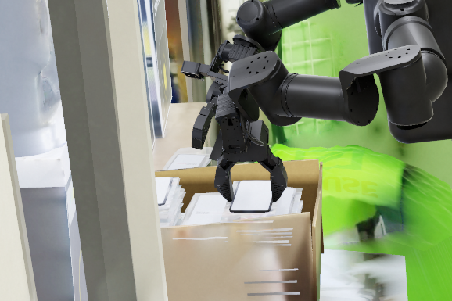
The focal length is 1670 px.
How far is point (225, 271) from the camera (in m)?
3.10
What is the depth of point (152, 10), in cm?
411.7
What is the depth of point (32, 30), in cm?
293.3
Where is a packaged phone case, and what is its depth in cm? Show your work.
Position in the image: (257, 194)
Endpoints: (226, 201), (278, 201)
Apparent size = 278 − 226 = 52 px
Actual size ≈ 9.8 cm
Depth = focal length × actual size ÷ apparent size = 1670 × 9.8 ÷ 52 = 314.7 cm
